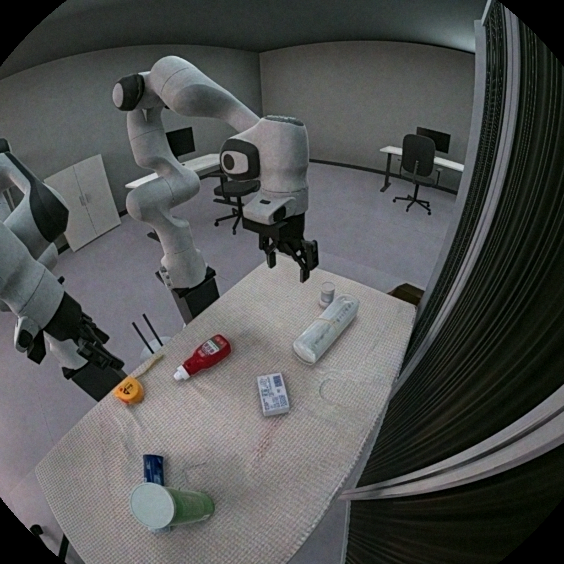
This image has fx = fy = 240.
* **the spot at [44, 217] camera depth:** 0.235 m.
* **sensor-to-yellow tape measure @ [125, 393] distance:** 0.481 m.
* **the spot at [145, 94] distance to camera:** 0.408 m.
